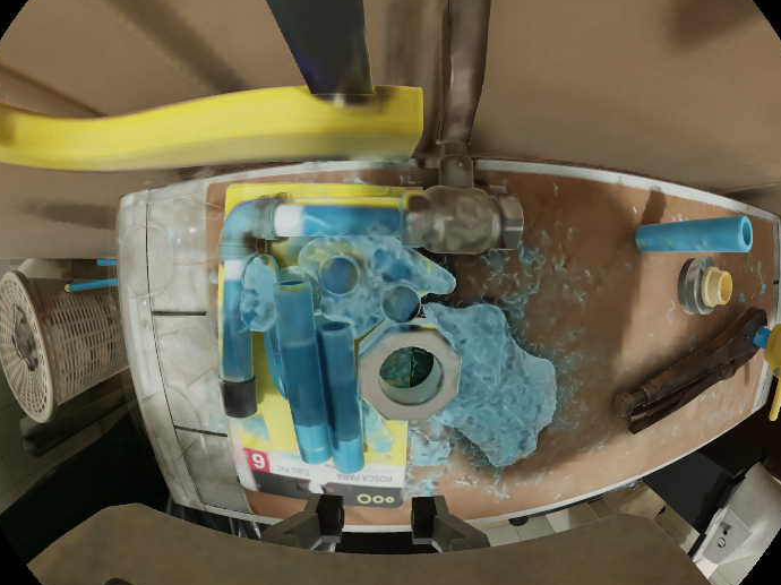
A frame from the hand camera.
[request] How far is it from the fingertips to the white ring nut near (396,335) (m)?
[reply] 0.088 metres
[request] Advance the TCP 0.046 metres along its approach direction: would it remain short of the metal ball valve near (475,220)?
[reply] no
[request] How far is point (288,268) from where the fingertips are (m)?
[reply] 0.140 metres
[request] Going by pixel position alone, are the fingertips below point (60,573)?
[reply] no
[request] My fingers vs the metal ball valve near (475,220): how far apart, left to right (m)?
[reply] 0.048 metres right
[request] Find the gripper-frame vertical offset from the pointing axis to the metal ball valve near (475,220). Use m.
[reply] 0.136 metres up
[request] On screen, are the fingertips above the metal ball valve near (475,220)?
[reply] no
